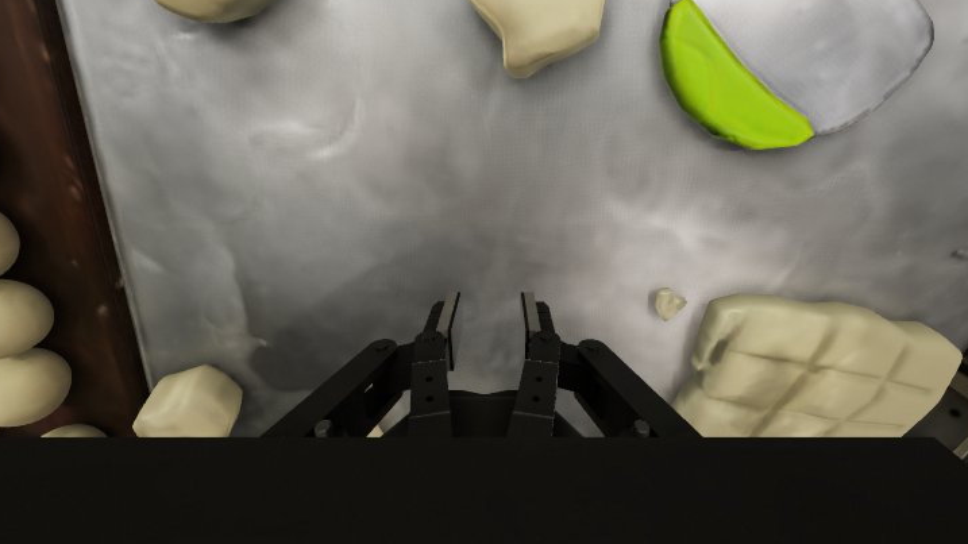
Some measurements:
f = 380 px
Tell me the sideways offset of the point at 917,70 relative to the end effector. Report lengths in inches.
Estimate: 9.9 inches right.
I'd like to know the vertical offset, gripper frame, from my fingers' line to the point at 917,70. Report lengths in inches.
The point at 917,70 is 4.6 inches up.
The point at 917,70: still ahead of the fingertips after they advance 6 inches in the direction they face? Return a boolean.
false
